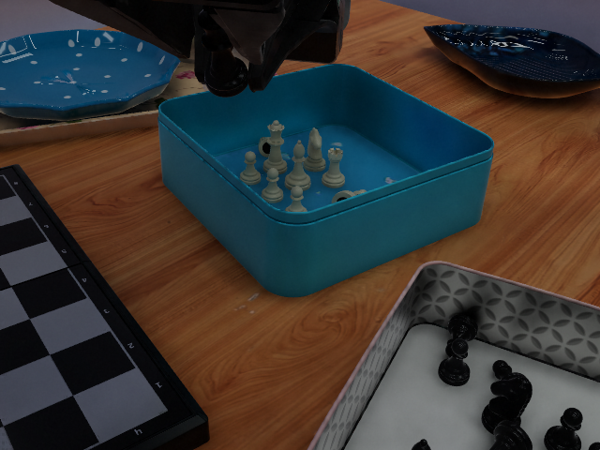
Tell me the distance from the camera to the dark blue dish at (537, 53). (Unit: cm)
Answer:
75.5 cm
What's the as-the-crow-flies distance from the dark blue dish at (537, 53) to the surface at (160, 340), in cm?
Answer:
58.7 cm
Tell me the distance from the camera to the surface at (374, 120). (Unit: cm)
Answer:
55.7 cm
